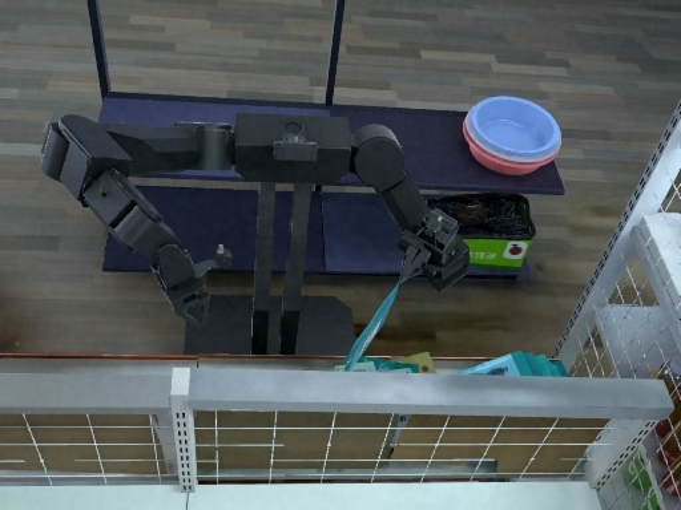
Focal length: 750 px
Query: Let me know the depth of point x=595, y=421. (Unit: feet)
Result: Somewhere near 5.1 ft.
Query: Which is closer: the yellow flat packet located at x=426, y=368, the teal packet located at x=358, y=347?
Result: It looks like the teal packet is nearer.
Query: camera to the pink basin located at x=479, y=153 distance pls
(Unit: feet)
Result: Roughly 9.3 ft.
